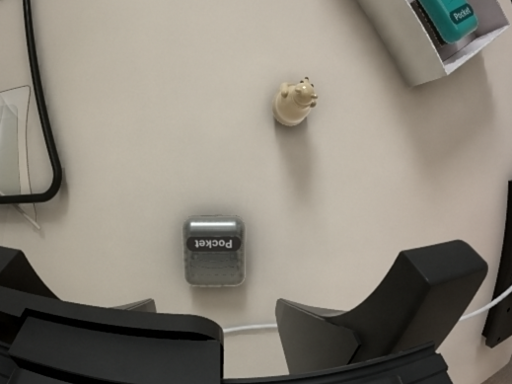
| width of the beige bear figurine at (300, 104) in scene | 23 mm |
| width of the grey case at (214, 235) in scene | 39 mm |
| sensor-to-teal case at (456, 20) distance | 147 mm |
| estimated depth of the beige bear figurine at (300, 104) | 156 mm |
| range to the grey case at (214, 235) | 173 mm |
